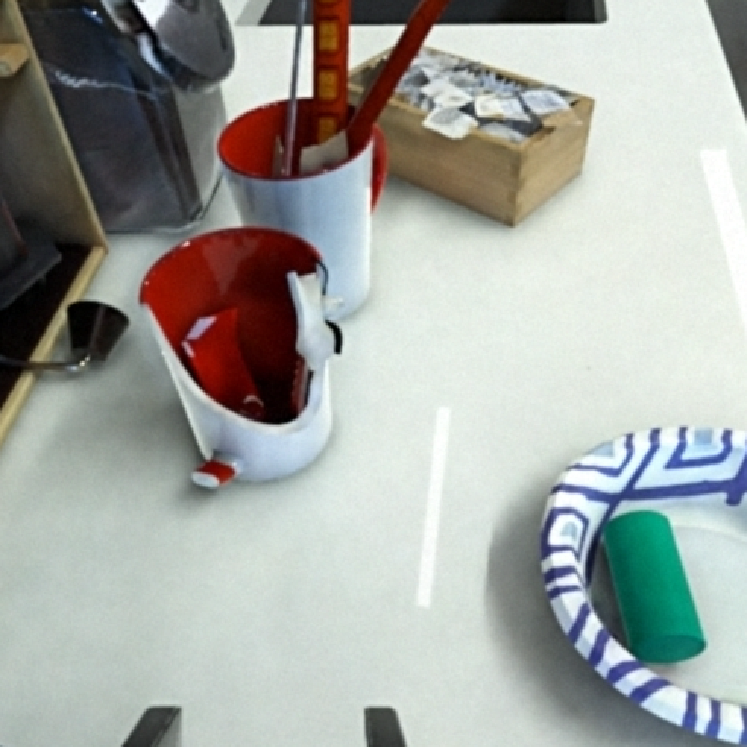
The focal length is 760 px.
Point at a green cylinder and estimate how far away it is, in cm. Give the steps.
Position in the image: (642, 557)
Edges: (627, 512), (673, 663)
Span in the image = sqrt((673 - 627)^2 + (663 - 512)^2) = 158 px
Real span ≈ 6.7 cm
Depth = focal length * real span / span in the image = 760 * 6.7 / 158 = 32.2 cm
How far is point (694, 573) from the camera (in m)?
0.358
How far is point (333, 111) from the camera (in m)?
0.448
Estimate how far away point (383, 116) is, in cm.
56.8
